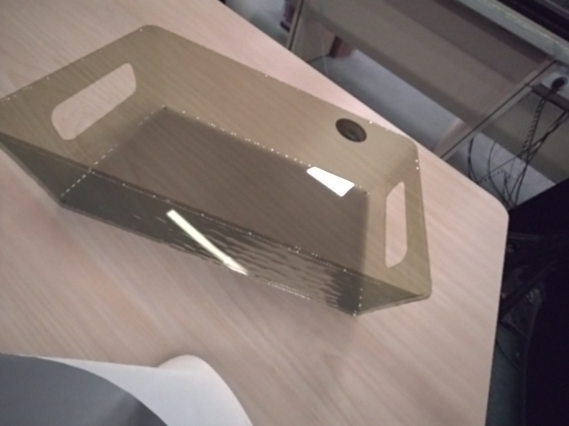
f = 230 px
<question>Quick one: depth of the spot at (240, 334)? I need it in centimeters.</question>
<answer>16.6</answer>
<question>At what distance from the camera does the translucent storage bin at pixel (233, 144) appear? I need it in centimeters.</question>
<answer>25.3</answer>
<question>Checking: how far is the translucent storage bin at pixel (233, 144) from the spot at (240, 334)? I need it in centimeters.</question>
<answer>18.4</answer>
<question>I'm trying to figure out how much farther back the spot at (454, 274) is than the spot at (142, 414). Any idea? I need it in centimeters.</question>
<answer>12.0</answer>
<question>What's the depth to the spot at (85, 330)? I need it in centimeters.</question>
<answer>14.4</answer>
